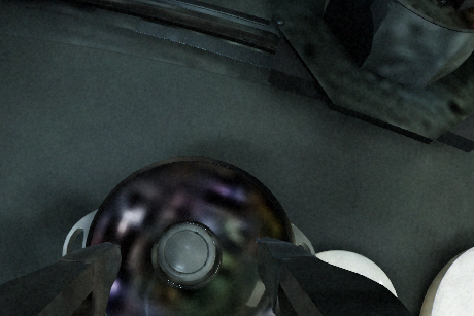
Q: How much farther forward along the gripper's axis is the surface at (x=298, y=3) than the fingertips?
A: 20.4 cm.
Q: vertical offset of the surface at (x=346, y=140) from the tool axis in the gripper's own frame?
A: Down by 2.6 cm.
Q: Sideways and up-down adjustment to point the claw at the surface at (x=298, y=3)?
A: Right by 8.4 cm, then up by 7.5 cm.
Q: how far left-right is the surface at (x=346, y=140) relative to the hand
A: Right by 12.1 cm.
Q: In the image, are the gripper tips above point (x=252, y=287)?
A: Yes.
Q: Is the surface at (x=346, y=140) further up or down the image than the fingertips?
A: Up.
